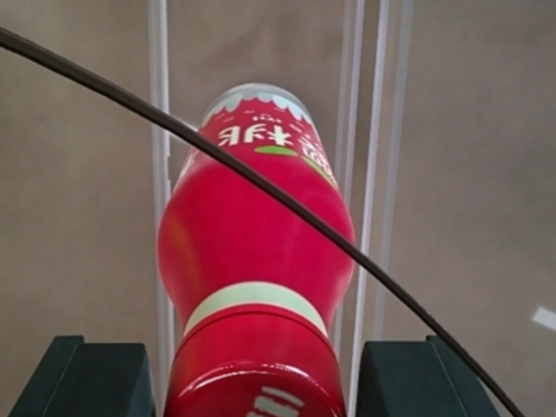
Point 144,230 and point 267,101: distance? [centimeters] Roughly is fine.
Best guess: 10cm.
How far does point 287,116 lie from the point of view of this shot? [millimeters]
The camera is 201mm from point 287,116.
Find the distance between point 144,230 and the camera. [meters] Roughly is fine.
It's 0.28m away.
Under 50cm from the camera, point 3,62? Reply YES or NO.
YES
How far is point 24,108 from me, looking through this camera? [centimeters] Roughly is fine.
Roughly 26cm from the viewpoint.
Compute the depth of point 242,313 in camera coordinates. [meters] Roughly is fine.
The depth is 0.10m.
